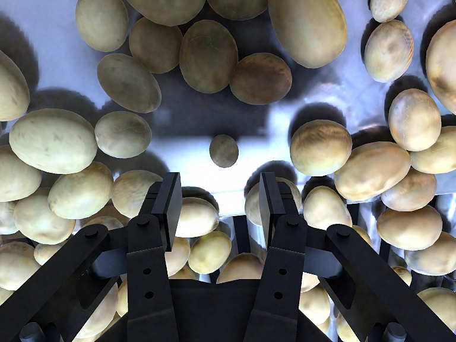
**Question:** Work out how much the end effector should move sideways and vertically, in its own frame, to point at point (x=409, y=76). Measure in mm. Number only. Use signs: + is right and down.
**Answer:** (118, -44)

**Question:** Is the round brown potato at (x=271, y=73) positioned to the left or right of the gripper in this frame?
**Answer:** right

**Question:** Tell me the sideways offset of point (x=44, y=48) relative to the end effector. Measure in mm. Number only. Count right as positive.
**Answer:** -106

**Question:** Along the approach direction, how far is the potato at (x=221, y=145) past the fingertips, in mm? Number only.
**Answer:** 48

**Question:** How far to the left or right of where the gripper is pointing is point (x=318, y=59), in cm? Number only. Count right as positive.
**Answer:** 5.0

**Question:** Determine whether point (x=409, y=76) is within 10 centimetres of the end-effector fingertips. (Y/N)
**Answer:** N.

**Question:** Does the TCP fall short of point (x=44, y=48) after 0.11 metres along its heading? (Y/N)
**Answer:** N.

